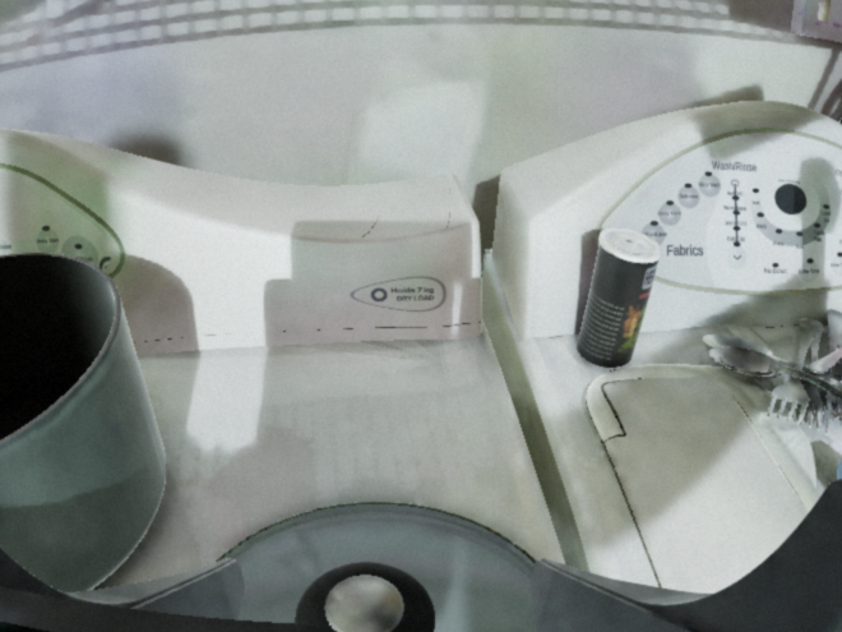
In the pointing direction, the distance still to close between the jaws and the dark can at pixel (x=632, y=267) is 243 mm.
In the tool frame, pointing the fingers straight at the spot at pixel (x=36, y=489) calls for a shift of 143 mm to the left and 44 mm down.
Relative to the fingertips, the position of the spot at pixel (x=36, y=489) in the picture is higher.
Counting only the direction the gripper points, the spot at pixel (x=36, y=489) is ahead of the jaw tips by 65 mm.
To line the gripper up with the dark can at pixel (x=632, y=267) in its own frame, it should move 152 mm to the right and 23 mm down.
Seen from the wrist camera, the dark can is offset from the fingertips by 152 mm to the right.
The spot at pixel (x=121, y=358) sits 181 mm from the gripper's fingertips.
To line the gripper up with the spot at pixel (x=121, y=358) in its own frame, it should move 122 mm to the left and 21 mm down.
